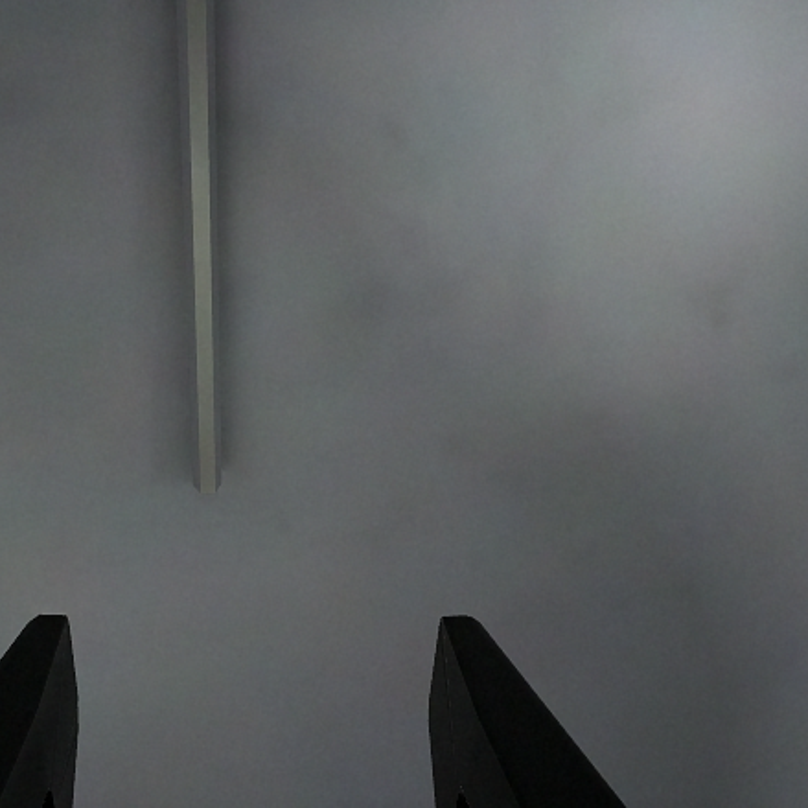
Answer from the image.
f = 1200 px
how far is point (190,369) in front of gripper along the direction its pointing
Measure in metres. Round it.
0.08 m or so.
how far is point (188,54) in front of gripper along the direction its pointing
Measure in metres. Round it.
0.08 m or so.
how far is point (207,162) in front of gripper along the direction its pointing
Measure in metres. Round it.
0.08 m or so.
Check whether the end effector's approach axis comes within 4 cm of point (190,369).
Yes.
